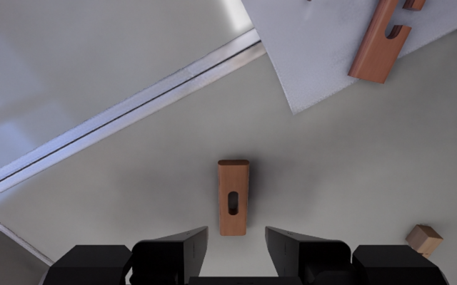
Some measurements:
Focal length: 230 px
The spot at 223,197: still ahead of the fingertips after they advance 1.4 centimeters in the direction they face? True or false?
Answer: true
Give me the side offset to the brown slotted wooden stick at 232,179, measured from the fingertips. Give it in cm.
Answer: left 0.3
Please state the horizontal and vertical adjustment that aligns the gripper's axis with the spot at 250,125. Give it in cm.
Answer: right 1.2 and up 9.0
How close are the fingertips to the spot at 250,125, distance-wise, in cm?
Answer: 9.1
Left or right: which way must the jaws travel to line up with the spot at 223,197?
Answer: left
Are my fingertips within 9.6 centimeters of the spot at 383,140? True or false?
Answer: false
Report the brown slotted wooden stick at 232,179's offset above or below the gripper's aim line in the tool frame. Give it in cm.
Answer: up 3.9
